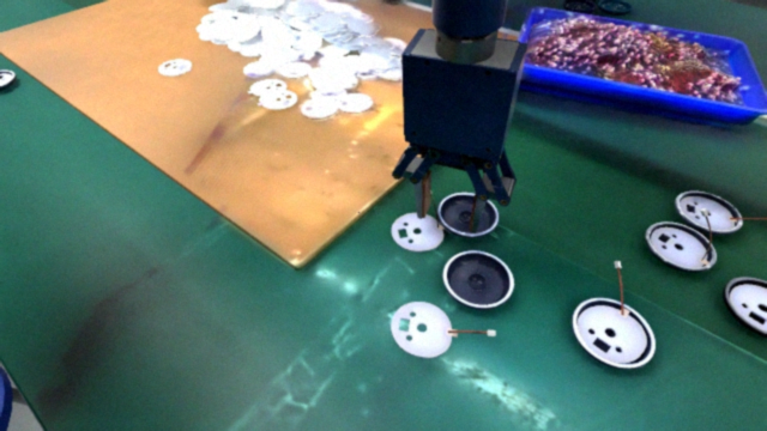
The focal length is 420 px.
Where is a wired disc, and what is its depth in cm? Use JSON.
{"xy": [423, 242], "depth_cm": 44.4}
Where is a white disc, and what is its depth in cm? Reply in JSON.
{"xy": [320, 108], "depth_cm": 61.0}
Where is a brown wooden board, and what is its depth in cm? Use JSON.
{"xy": [165, 122], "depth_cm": 59.6}
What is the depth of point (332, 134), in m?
0.572
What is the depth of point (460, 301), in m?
0.383
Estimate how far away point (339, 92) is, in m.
0.640
